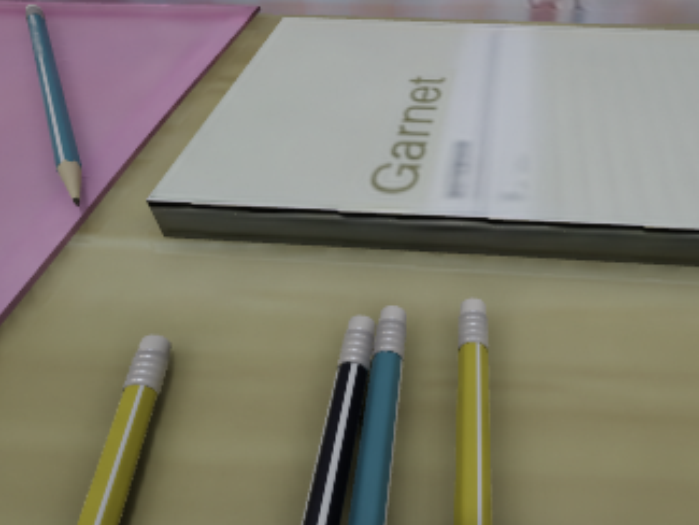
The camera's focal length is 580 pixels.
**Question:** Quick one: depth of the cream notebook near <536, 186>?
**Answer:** approximately 16.1 cm

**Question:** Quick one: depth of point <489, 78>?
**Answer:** approximately 21.3 cm

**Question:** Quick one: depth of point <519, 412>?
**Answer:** approximately 12.2 cm

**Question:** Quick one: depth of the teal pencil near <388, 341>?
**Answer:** approximately 13.4 cm

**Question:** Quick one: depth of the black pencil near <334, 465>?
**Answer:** approximately 11.3 cm

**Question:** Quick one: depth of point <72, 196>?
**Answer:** approximately 19.5 cm

